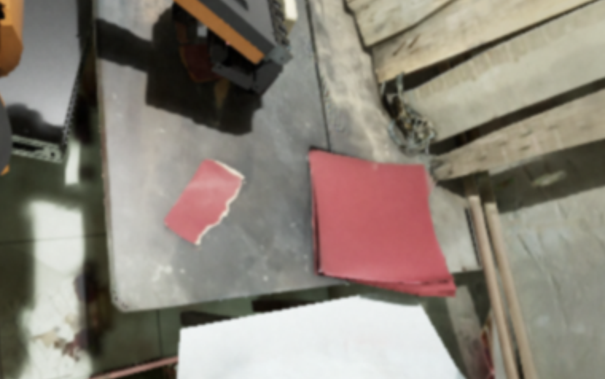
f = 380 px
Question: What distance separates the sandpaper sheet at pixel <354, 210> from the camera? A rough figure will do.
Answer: Approximately 67 cm.

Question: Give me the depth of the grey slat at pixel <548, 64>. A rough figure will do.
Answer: Approximately 61 cm.

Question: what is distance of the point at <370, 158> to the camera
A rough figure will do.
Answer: Approximately 73 cm.

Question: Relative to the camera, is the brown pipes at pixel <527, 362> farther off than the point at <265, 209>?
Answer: Yes.

